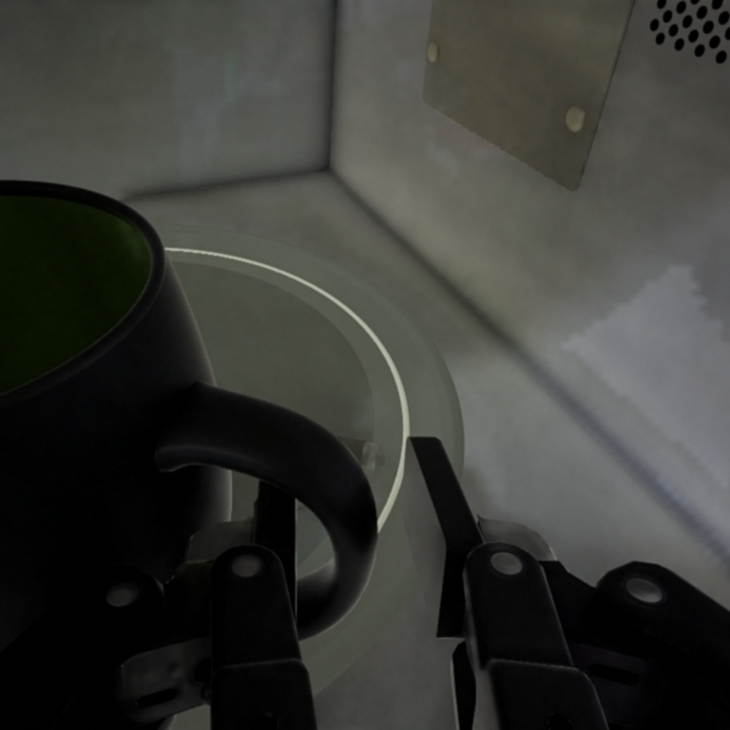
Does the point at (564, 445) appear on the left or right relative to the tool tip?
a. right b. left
a. right

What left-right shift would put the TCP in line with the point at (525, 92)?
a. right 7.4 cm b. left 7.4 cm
a. right 7.4 cm

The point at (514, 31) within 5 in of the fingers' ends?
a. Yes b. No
b. No

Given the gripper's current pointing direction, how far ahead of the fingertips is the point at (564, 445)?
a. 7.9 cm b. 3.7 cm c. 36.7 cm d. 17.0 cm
a. 7.9 cm

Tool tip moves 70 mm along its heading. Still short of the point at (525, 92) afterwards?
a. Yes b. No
a. Yes

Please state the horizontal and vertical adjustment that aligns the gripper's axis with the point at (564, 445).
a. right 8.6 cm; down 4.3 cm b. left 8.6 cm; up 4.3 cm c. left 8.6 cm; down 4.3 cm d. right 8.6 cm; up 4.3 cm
a. right 8.6 cm; down 4.3 cm

